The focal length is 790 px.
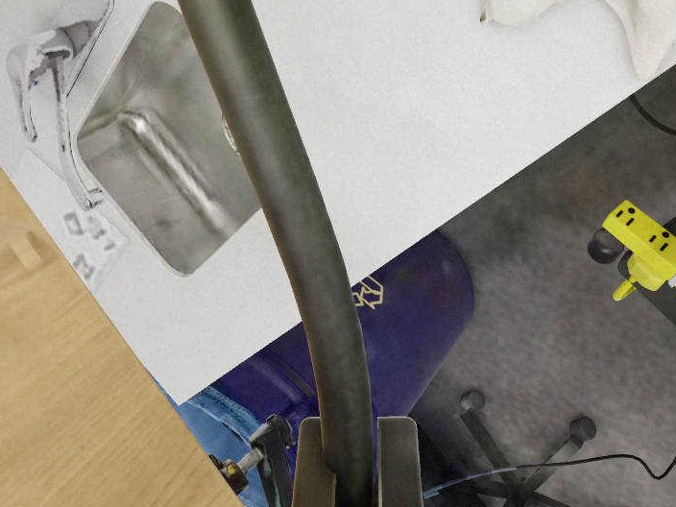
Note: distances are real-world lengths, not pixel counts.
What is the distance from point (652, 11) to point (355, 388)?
0.57 metres

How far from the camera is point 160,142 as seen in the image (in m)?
1.29

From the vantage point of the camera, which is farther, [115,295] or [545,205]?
[545,205]

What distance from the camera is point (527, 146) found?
2.446 feet

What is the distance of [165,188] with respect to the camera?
4.190 feet

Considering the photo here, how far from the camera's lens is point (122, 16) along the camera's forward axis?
97.8cm

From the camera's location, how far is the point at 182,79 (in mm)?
1191

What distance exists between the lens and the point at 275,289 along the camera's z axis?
1.08 m

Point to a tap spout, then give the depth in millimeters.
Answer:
(88, 199), 956 millimeters

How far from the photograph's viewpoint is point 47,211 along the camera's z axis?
131.4 centimetres

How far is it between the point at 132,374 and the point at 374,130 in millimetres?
560

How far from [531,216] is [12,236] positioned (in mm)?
1619

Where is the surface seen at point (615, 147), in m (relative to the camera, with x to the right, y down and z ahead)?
(0.576, -0.220, 1.619)

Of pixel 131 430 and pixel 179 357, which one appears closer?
pixel 131 430

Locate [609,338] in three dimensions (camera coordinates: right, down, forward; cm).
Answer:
(65.0, 20.4, 186.7)

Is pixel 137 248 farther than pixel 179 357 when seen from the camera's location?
No

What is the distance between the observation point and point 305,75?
85.8 cm

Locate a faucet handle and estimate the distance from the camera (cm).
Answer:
(19,61), 97.2 cm

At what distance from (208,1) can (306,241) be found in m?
0.03
